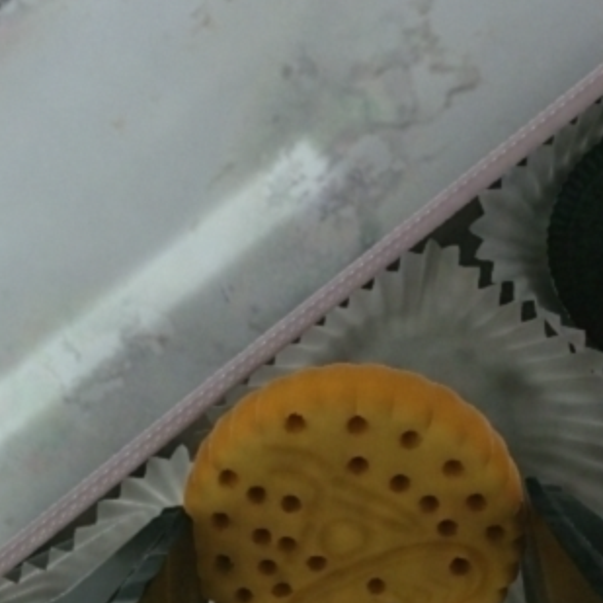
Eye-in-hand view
Is the separation between the orange cookie at pixel (358, 498) and the camera under 80 millimeters? (yes/no)
no
depth of point (422, 447)
Report lengths in millimetres.
128 millimeters from the camera.
What's the depth of point (168, 272) in this frame? Report lengths in millimetres.
Approximately 195 millimeters.
What is the depth value of point (494, 469)? Report lengths in millimetres.
Looks like 129 millimeters.
Point (518, 523) and point (561, 16): which one is nearer to the camera?
Point (518, 523) is nearer.
Find the distance between point (229, 344) and the camera. Report lengths in millimetres.
About 194 millimeters.
